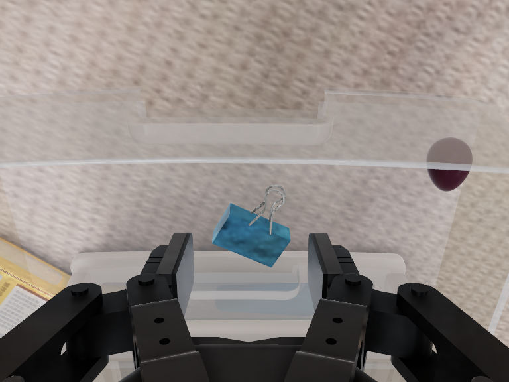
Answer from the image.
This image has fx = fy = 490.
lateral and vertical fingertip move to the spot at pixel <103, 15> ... left 2.8 inches, up 3.6 inches
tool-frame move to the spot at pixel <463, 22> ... right 4.1 inches, up 3.5 inches, forward 3.1 inches
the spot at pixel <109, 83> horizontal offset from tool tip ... left 2.9 inches
